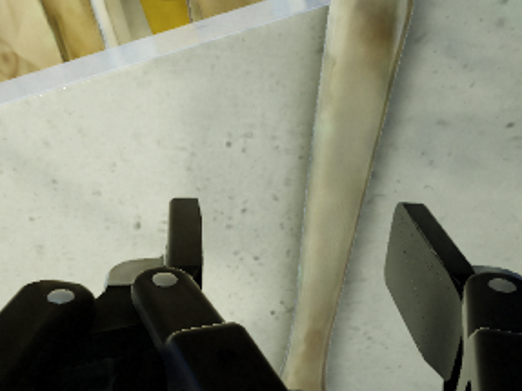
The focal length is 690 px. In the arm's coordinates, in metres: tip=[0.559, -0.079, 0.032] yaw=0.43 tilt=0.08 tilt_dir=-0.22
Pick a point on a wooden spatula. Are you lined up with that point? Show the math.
Wooden spatula: at (330, 204)
Going straight down, the gripper lands at: (237, 114)
Offset right in the image ~ 0.036 m
Offset up in the image ~ -0.031 m
Image right, in the arm's axes = (cos(yaw), sin(yaw)) = (cos(0.43), sin(0.43)) = (0.909, 0.417)
Image up, in the arm's axes = (-sin(yaw), cos(yaw)) = (-0.417, 0.909)
Move = offset right * image right + offset up * image up = 0.036 * (0.909, 0.417) + (-0.031) * (-0.417, 0.909) = (0.046, -0.013) m
Goal = tip + move = (0.559, -0.079) + (0.046, -0.013) = (0.605, -0.092) m
Length of the move = sqrt(0.046**2 + (-0.013)**2) = 0.048 m
Lined up (within 0.02 m)? 0.048 >= 0.02, so no
